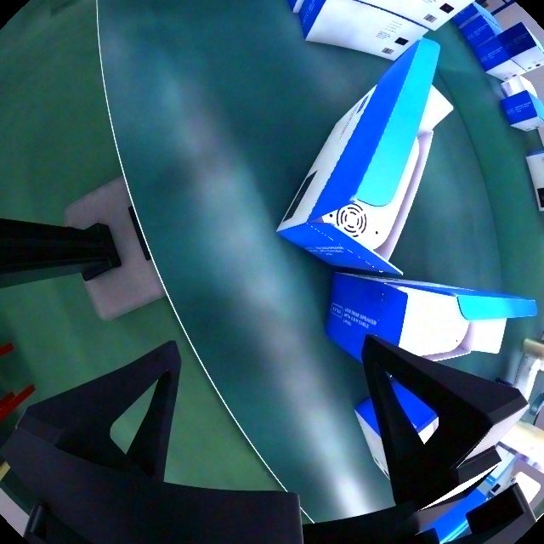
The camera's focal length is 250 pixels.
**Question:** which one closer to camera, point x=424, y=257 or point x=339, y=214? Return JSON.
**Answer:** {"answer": "point x=339, y=214"}

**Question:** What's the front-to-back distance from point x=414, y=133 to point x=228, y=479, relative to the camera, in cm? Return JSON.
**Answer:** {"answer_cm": 101.2}

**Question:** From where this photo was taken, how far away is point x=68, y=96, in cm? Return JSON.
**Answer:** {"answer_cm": 76.5}

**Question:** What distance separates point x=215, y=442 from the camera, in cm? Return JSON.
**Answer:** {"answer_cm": 107.9}

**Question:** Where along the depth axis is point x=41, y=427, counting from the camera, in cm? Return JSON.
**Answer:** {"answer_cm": 3.2}

